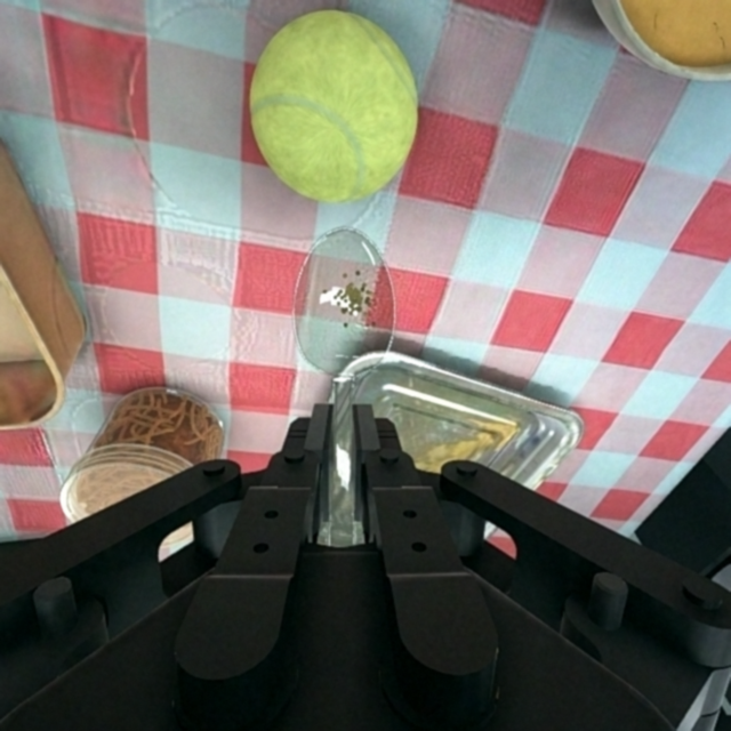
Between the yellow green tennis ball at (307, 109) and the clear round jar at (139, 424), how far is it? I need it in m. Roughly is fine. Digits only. 0.20
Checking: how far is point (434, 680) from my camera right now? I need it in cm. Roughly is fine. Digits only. 5
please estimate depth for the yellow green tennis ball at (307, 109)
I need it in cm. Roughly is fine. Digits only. 15
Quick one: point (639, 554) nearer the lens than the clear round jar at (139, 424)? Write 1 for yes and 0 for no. 1
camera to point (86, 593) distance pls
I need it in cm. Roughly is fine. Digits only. 8
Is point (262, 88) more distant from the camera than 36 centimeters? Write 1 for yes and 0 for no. 0
